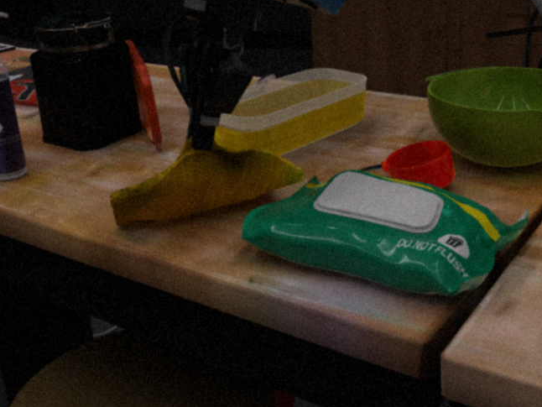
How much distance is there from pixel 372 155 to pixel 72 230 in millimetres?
385

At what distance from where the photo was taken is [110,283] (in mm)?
877

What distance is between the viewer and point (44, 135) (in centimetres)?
114.5

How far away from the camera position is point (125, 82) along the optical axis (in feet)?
3.69

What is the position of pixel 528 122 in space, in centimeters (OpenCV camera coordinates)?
(28.2, -8.9, 85.5)

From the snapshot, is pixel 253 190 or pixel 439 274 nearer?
pixel 439 274

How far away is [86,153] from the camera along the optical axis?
109.7 centimetres

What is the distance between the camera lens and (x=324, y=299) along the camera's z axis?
0.70m

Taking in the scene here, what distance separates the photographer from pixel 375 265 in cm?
69.5

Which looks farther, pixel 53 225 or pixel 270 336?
pixel 53 225

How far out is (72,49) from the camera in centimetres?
106.7

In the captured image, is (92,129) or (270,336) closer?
(270,336)

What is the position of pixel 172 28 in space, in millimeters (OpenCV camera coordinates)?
(-106, -188, 841)

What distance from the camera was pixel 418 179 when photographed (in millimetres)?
860

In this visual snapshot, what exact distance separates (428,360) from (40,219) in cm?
48.1

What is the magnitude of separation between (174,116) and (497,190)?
54.4 cm

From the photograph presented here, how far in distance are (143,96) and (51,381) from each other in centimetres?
39.9
